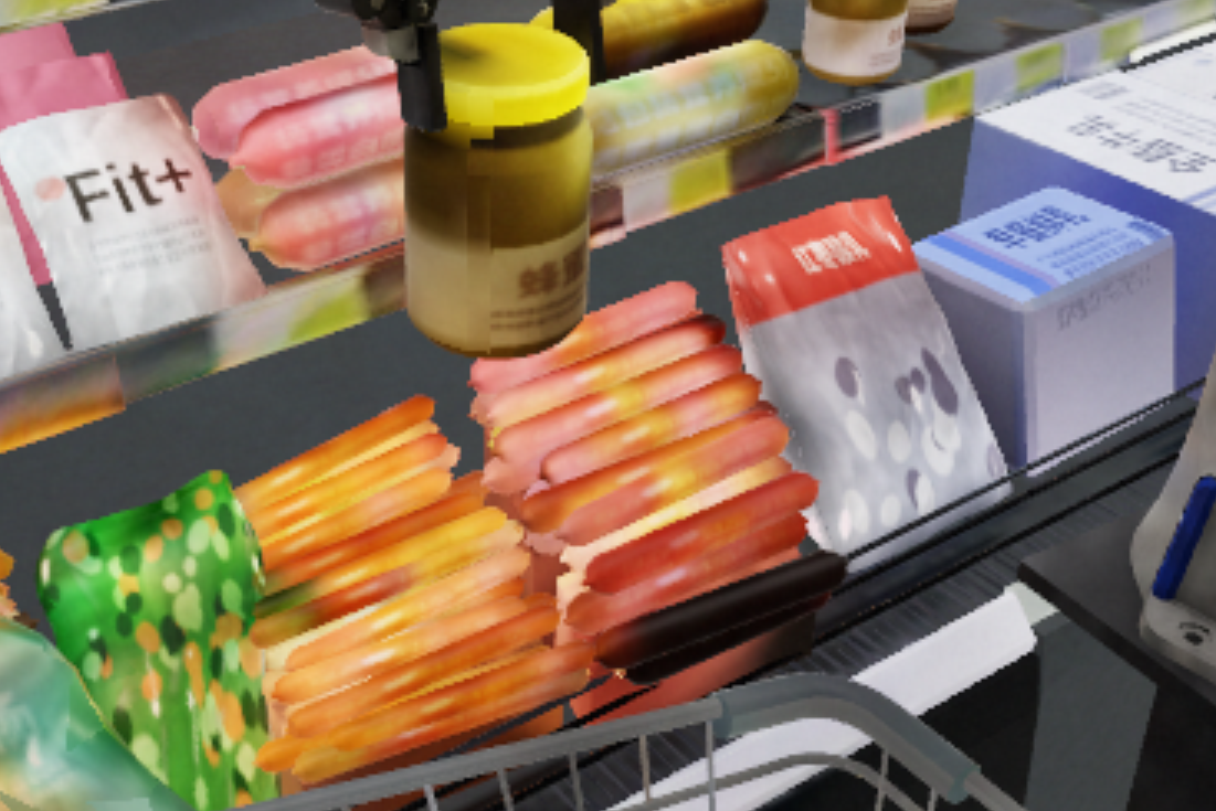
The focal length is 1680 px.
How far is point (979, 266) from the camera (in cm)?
127.3
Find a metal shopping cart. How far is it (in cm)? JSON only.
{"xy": [790, 690], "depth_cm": 68.6}
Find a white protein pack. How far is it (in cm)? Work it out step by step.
Pixel: (150, 233)
Edge pixels: (43, 248), (211, 182)
Size in the image = sqrt((211 - 43)^2 + (248 - 182)^2) = 180 px
True size ≈ 10.5 cm
Depth = focal length * true size / size in the image = 1680 * 10.5 / 180 = 98.0 cm
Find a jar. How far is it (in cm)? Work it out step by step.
Pixel: (505, 263)
Edge pixels: (498, 23), (498, 360)
Size in the image = 360 - 23 = 337 px
True size ≈ 12.3 cm
Depth = focal length * true size / size in the image = 1680 * 12.3 / 337 = 61.3 cm
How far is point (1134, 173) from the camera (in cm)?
136.8
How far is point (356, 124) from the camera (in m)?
0.963
